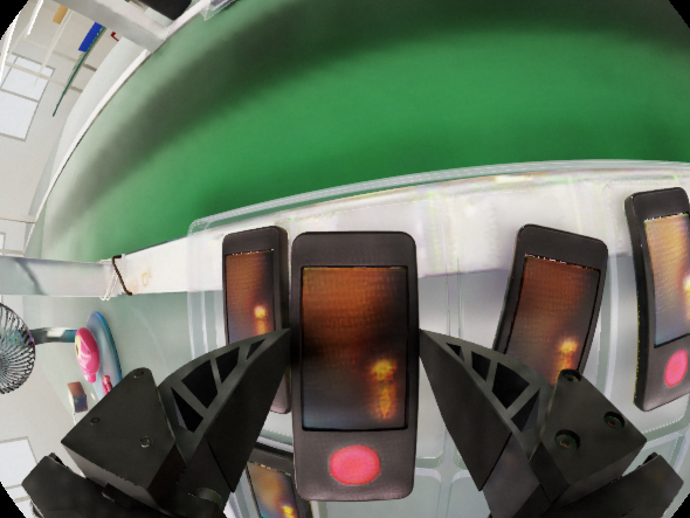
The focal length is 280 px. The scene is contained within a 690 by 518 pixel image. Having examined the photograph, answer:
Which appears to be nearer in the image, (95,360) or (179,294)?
(179,294)

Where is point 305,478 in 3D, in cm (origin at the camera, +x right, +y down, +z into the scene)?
(-1.8, 9.8, 9.9)

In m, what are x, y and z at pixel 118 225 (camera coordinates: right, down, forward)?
(-0.340, -0.051, 0.331)

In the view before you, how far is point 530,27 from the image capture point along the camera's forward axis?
0.14 meters

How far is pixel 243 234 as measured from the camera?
18.8cm

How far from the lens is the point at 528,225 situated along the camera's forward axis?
0.12 meters

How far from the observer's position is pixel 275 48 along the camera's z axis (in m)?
0.23

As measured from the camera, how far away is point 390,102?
0.583ft

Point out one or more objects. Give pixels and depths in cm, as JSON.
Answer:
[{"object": "grey desk fan", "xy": [68, 332], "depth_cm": 31.3}]

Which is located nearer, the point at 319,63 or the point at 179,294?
the point at 319,63

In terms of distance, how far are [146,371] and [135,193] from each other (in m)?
0.37

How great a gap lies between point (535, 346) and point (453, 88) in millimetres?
168

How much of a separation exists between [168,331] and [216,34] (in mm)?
391

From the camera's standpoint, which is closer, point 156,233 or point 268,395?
point 268,395

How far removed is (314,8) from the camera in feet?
0.71

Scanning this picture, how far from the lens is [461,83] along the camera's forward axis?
0.16 m

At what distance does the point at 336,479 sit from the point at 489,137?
0.669ft

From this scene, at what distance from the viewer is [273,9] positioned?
0.24 meters
